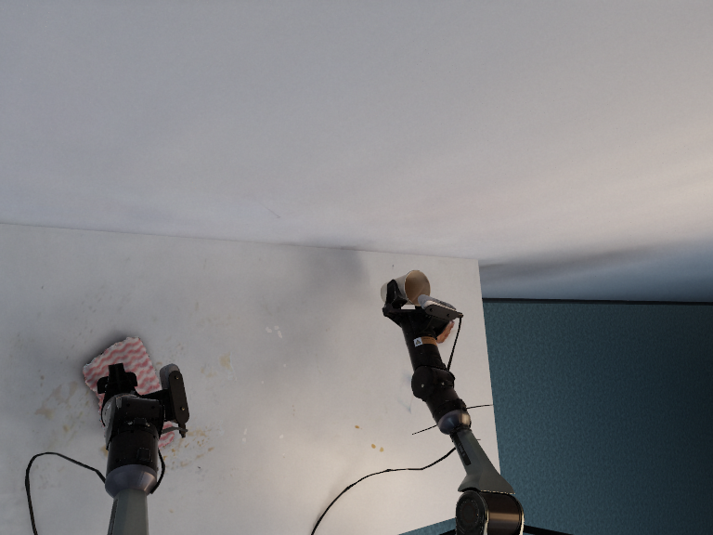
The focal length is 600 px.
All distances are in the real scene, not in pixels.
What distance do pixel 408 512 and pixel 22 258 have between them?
902 millimetres

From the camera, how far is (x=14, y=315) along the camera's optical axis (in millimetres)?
901

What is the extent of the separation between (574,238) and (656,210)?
0.780ft

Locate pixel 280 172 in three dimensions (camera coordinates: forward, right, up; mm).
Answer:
(768, -97, 122)

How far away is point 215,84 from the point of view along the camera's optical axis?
0.526 m

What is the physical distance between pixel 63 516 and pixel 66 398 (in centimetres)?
17.3

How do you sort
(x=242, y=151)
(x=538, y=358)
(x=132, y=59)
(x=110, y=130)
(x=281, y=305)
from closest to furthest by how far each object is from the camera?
(x=132, y=59) < (x=110, y=130) < (x=242, y=151) < (x=281, y=305) < (x=538, y=358)

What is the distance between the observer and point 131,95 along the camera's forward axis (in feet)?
1.751

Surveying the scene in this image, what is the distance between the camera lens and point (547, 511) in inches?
105.82

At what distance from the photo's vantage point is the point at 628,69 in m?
0.552

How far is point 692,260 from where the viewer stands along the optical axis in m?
1.865

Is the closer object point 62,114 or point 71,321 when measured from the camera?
point 62,114

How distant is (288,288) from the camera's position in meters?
1.198

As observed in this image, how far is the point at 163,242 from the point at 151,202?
0.692 ft

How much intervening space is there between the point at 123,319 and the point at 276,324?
290 mm

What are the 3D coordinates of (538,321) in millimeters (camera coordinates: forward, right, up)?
(2890, 883, -263)

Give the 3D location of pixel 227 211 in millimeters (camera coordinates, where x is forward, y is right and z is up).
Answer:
(932, -201, 88)

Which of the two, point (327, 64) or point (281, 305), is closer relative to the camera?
point (327, 64)

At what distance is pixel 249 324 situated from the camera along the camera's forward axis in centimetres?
113.3

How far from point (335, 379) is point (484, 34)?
2.861 ft

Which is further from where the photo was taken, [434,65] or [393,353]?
[393,353]

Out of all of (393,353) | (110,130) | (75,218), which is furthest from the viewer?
(393,353)

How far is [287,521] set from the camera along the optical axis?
3.641ft
